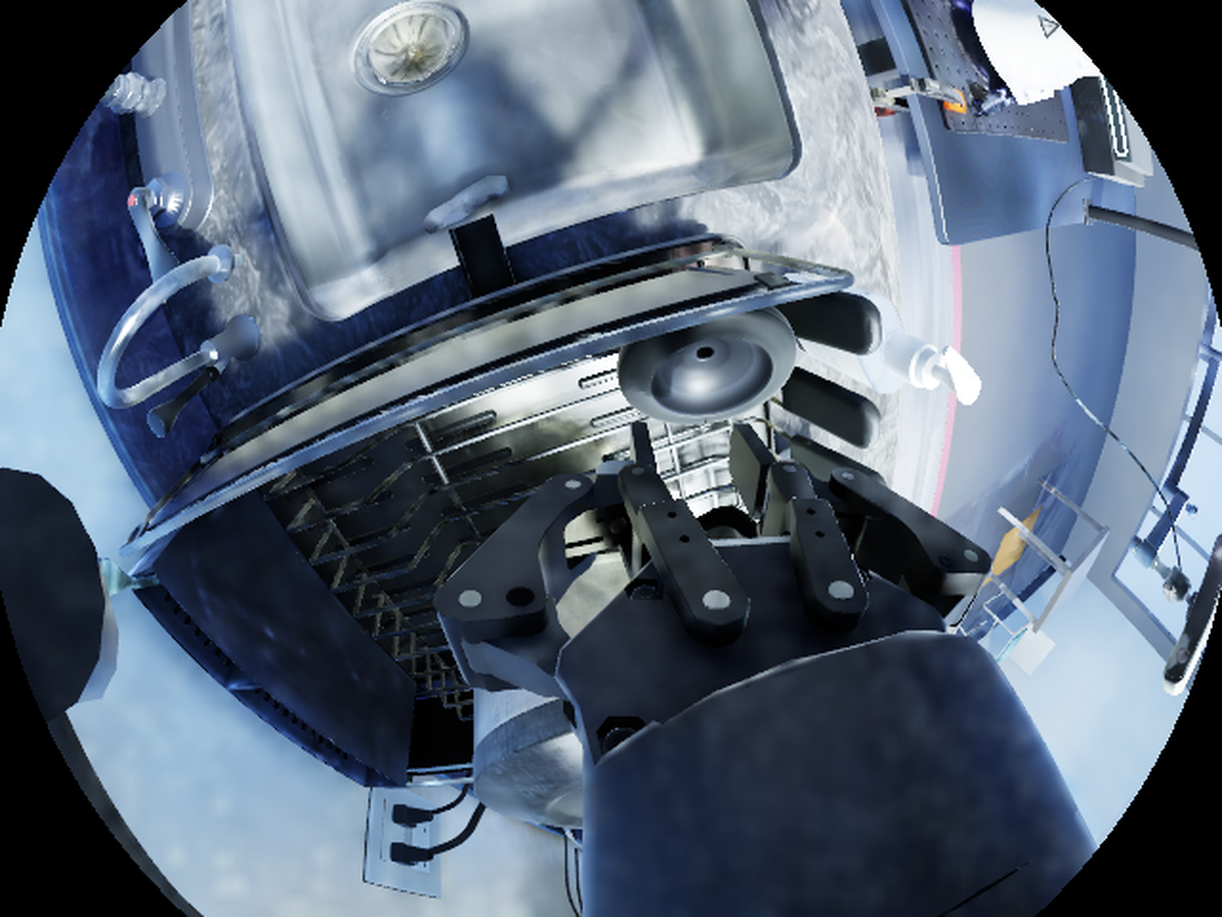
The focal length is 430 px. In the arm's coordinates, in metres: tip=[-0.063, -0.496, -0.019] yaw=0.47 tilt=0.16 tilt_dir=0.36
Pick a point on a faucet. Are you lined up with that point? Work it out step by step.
Faucet: pixel (191, 216)
Where the gripper would land: (656, 402)
Error right in the picture ≈ -0.309 m
Error up in the picture ≈ 0.153 m
Picture right, in the arm's axes = (cos(yaw), sin(yaw)) = (cos(0.47), sin(0.47)) = (0.892, 0.453)
Picture up, in the arm's axes = (-sin(yaw), cos(yaw)) = (-0.453, 0.892)
Move = error right × picture right + error up × picture up = -0.309 × (0.892, 0.453) + 0.153 × (-0.453, 0.892) = (-0.345, -0.004) m
New position = tip + move = (-0.063, -0.496) + (-0.345, -0.004) = (-0.408, -0.500) m
Distance to move = √((-0.345)² + (-0.004)²) = 0.345 m
Lined up (within 0.02 m)? 0.345 ≥ 0.02, so no
